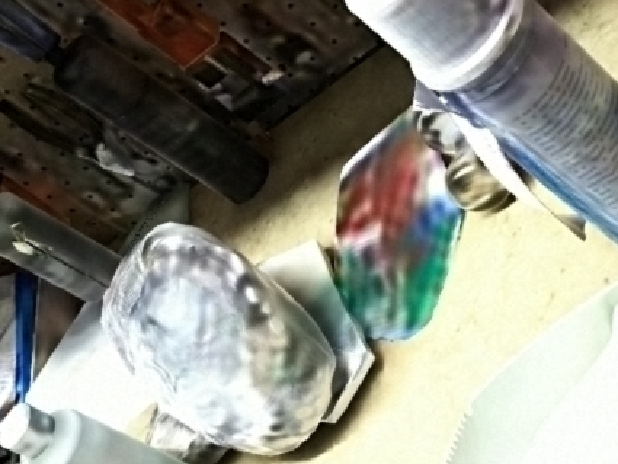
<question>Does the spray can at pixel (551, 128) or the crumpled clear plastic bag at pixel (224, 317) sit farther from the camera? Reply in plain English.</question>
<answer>the crumpled clear plastic bag</answer>
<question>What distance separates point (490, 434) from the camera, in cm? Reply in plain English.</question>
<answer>Somewhere near 79.7cm.</answer>
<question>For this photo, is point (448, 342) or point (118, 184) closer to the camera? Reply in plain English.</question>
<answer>That would be point (448, 342).</answer>
